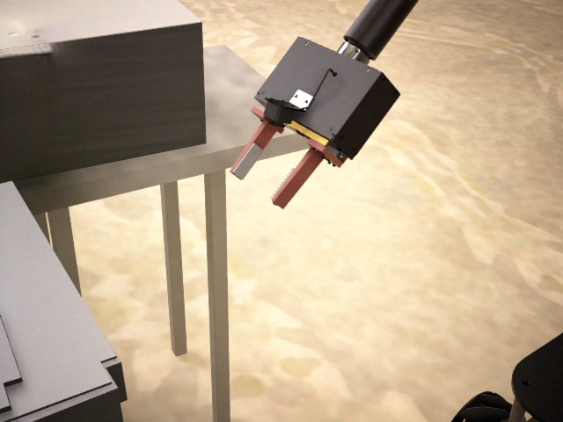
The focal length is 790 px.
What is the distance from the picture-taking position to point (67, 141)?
98.8 centimetres

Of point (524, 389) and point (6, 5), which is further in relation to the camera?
point (524, 389)

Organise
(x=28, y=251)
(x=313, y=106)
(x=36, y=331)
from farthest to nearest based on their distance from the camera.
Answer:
(x=313, y=106) > (x=28, y=251) > (x=36, y=331)

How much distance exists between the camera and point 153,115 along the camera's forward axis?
3.360 feet

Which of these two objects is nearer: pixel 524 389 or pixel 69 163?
pixel 69 163

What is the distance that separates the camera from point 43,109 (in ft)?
3.13

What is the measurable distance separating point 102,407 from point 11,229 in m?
0.18

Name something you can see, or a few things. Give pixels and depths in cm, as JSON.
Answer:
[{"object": "grey rectangular block", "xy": [61, 128], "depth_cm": 97.6}]

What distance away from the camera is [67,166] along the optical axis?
1.00 meters

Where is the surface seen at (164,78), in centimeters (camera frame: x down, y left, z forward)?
(-16.8, 14.8, 100.5)

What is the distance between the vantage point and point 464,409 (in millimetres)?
1304

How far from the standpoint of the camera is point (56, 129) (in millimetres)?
974

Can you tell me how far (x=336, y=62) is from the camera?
2.756 feet

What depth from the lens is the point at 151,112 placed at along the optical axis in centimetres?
102.1

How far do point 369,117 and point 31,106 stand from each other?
0.41 metres

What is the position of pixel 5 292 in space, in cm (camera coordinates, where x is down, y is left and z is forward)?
(5.1, 17.2, 49.4)

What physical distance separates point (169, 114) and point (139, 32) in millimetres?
119

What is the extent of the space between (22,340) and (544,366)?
2.956ft
